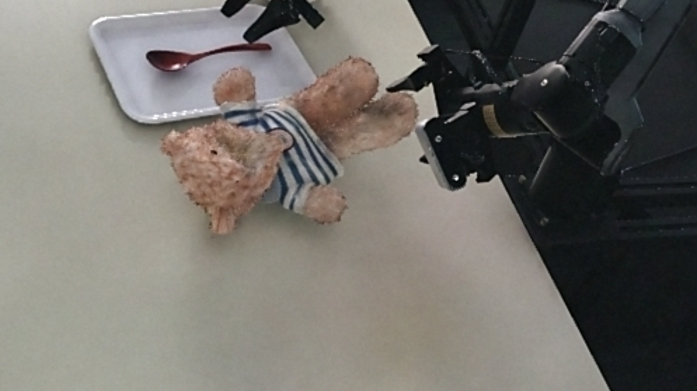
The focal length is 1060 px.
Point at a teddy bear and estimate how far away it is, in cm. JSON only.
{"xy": [274, 149], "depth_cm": 116.0}
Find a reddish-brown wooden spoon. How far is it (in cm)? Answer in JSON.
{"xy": [153, 58], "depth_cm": 133.6}
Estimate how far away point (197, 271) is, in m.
1.13
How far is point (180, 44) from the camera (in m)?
1.39
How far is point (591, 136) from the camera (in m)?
1.23
